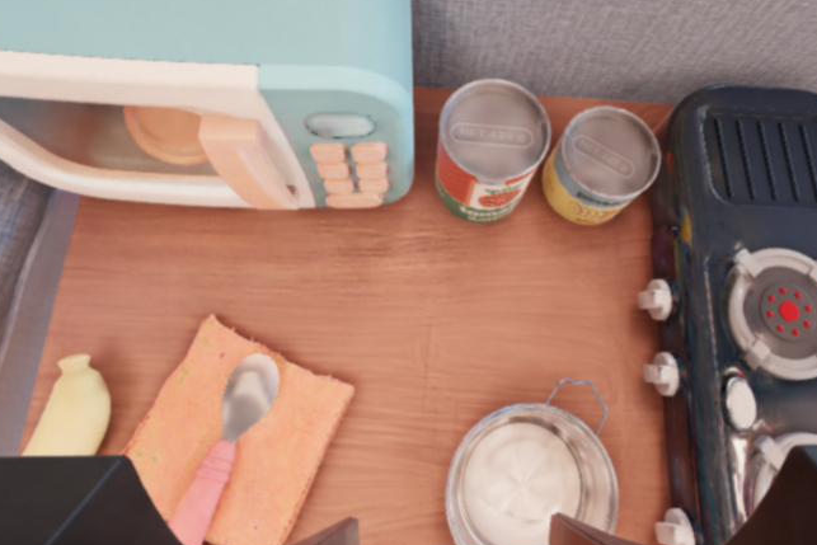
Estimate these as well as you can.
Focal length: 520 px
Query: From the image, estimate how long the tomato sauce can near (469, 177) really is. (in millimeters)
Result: 96 millimetres
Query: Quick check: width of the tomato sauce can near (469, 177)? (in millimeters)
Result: 62 millimetres
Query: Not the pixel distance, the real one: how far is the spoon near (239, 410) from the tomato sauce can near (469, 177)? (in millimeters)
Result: 196 millimetres
